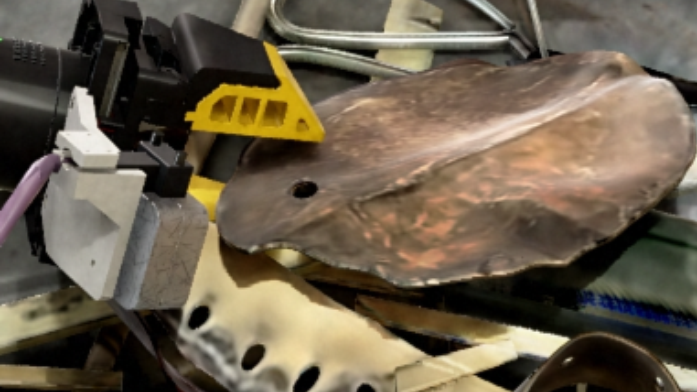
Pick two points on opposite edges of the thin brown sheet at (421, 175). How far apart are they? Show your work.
Real size ≈ 18.5 cm
Edges: (216, 203), (696, 139)
Apparent size = √((696 − 216)² + (203 − 139)²) = 484 px
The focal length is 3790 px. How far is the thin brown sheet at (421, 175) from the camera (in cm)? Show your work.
Depth = focal length × real size ÷ apparent size = 3790 × 18.5 ÷ 484 = 144.9 cm
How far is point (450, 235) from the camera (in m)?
1.41
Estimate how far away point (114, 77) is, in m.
1.41
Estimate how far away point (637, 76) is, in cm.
150.9
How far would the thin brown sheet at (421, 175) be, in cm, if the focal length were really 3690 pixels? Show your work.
Depth = focal length × real size ÷ apparent size = 3690 × 18.5 ÷ 484 = 141.0 cm
